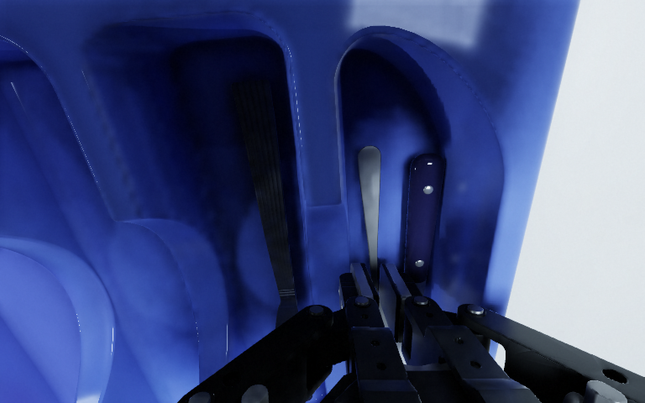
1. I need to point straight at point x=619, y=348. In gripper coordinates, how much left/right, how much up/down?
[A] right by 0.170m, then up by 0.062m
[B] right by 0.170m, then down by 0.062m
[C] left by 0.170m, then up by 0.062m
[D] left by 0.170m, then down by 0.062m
B
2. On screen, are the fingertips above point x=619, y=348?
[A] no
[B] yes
B
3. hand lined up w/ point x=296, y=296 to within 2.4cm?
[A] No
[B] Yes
A
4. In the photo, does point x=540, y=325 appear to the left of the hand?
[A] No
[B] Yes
A
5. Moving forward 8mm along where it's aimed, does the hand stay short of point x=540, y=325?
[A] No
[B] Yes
B
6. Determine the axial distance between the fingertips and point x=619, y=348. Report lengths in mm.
25mm
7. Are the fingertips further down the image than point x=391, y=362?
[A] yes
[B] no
B
